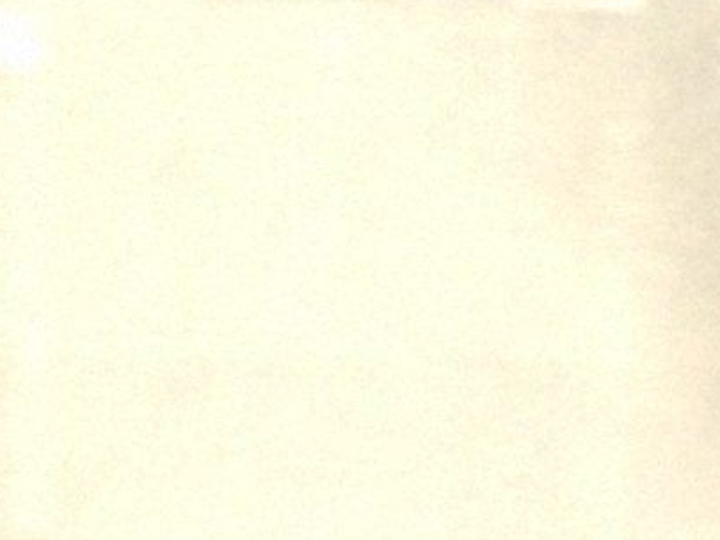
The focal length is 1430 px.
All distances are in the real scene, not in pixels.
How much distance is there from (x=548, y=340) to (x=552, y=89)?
2.1cm

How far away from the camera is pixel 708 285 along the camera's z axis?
0.124 m

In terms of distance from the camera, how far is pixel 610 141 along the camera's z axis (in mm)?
122

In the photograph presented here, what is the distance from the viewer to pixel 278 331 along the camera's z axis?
12.3cm

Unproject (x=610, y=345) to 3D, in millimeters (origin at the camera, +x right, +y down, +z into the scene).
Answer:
(22, 7, 125)

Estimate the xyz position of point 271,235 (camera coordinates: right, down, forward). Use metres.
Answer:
(-0.008, -0.003, 0.122)

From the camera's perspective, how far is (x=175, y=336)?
123 mm

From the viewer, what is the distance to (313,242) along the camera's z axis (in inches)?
4.81

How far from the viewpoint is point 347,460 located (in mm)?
125

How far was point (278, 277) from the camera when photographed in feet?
0.402

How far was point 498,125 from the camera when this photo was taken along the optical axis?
12.1 cm

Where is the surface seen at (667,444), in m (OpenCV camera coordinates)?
(0.027, 0.015, 0.126)

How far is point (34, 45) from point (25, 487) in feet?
0.127

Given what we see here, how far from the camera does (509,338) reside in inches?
4.89
